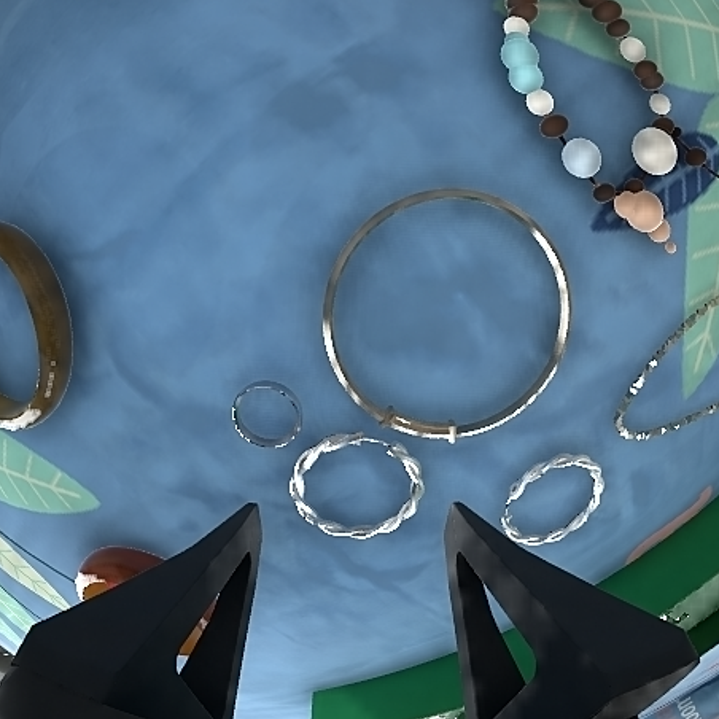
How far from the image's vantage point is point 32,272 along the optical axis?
8.1cm

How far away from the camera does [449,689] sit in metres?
0.151

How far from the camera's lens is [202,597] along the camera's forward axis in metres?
0.061

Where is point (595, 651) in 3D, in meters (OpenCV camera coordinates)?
(0.033, 0.039, 0.036)

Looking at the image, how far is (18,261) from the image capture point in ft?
0.256

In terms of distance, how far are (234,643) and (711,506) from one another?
218mm

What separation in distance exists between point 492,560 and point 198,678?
77 millimetres

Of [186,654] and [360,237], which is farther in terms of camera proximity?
[186,654]

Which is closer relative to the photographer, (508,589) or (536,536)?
(508,589)

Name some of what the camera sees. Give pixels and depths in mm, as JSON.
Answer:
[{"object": "thin silver bangle", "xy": [497, 202], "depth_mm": 87}, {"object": "plain silver ring", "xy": [248, 438], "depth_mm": 110}, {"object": "bead bracelet", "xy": [643, 209], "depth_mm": 82}, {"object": "twisted silver hoop", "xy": [298, 497], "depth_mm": 117}]

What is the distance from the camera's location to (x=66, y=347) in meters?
0.093

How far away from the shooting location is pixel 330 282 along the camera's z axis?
0.095 meters

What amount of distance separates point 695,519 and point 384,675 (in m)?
0.195

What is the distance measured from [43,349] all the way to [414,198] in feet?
0.357

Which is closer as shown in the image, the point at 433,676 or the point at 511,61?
the point at 511,61

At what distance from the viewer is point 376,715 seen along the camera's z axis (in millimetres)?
158

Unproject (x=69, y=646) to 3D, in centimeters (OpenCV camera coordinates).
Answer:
(-4.0, 3.9, 3.3)

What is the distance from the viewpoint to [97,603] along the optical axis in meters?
0.045
